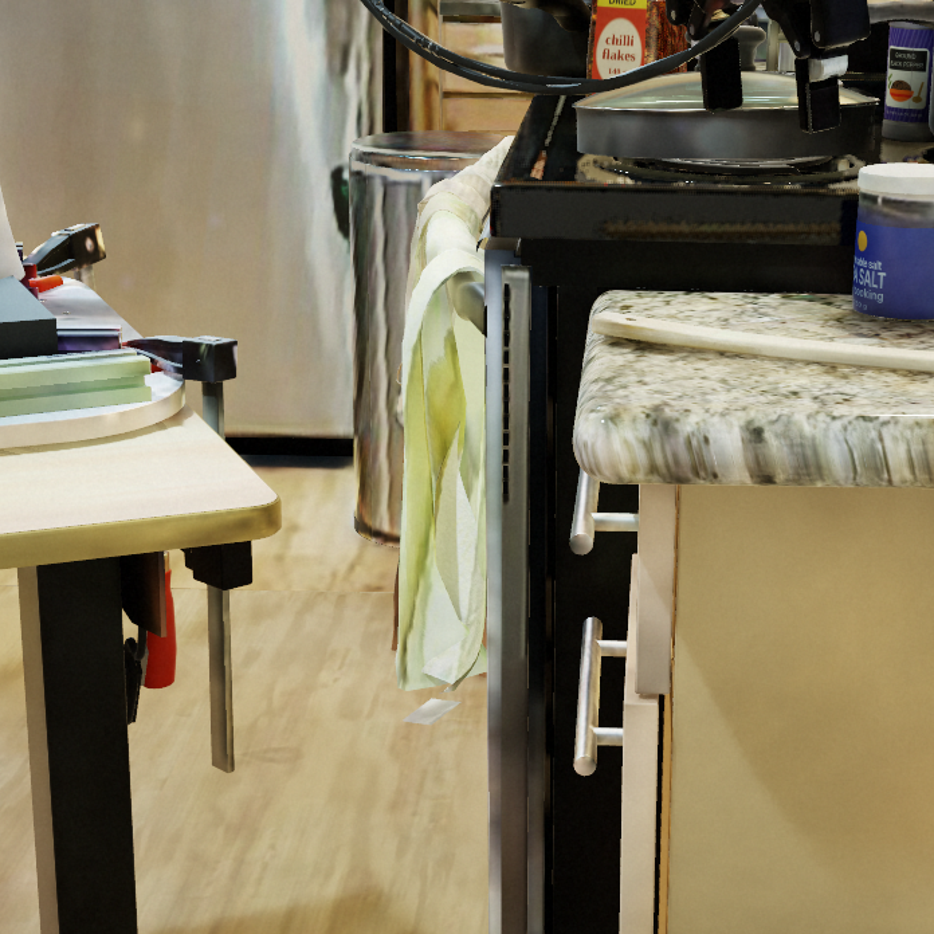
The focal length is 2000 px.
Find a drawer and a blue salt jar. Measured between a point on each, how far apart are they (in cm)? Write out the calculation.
Drawer: at (634, 851), depth ≈ 105.0 cm
Blue salt jar: at (923, 234), depth ≈ 112.0 cm
Offset in the image plane ≈ 37.0 cm
Depth offset = 112.0 - 105.0 = 7.0 cm
Total distance = √(offset in the image plane² + depth offset²) = √(37.0² + 7.0²) = 37.7 cm
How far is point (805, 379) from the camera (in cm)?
100.3
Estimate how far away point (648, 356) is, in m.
1.042
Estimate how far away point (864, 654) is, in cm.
102.4
